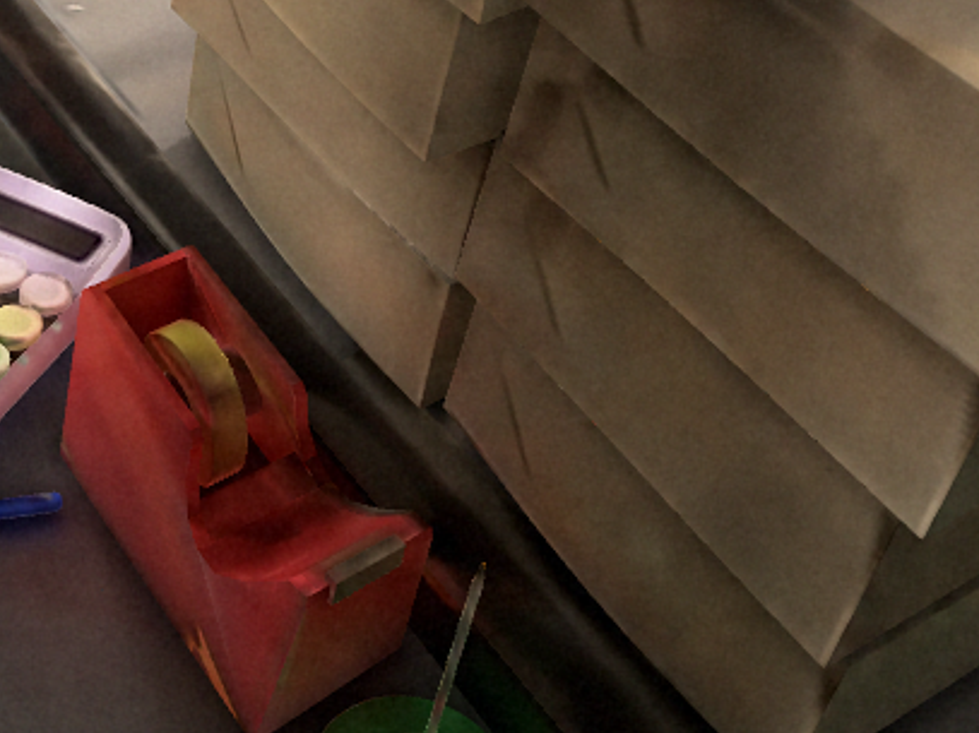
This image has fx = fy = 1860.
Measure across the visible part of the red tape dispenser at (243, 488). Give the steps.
True size ~ 15.2 cm
Edge pixels: (105, 281), (365, 670)
Apparent size = sqrt((365 - 105)**2 + (670 - 281)**2) = 468 px
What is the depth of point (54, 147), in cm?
76.0
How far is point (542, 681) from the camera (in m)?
0.577
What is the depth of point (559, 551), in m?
0.605
